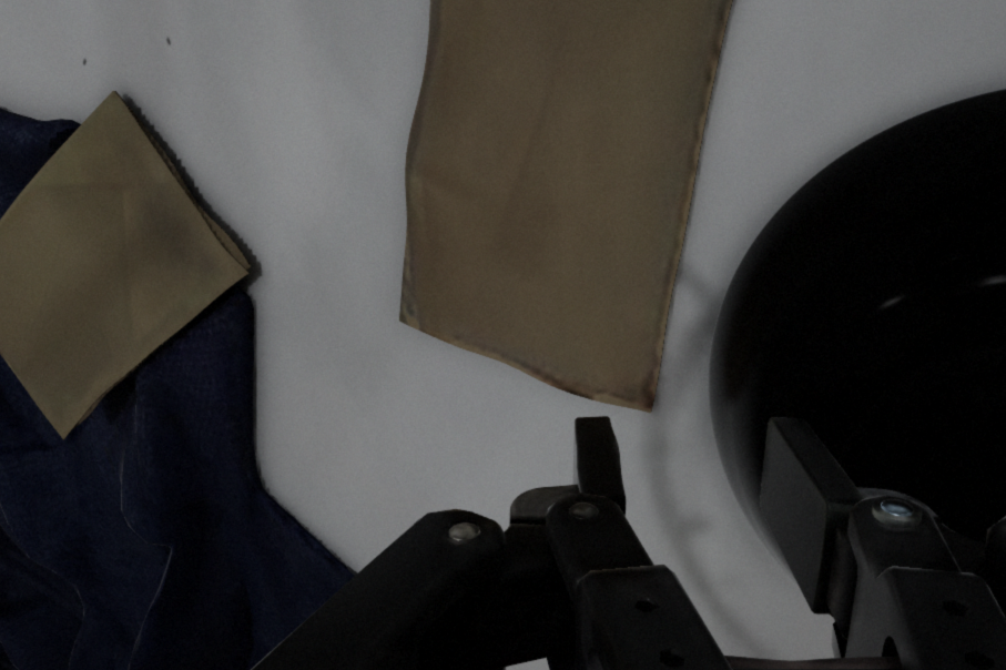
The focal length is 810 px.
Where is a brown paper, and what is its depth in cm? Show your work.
Location: (121, 284)
Opposite edges: (22, 190), (161, 345)
Size in the image = sqrt((161 - 22)^2 + (345 - 190)^2) = 208 px
Actual size ≈ 10.5 cm
Depth = focal length * actual size / size in the image = 810 * 10.5 / 208 = 40.9 cm
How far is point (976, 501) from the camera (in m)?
0.213
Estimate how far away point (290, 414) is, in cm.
40.4
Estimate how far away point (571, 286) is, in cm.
29.9
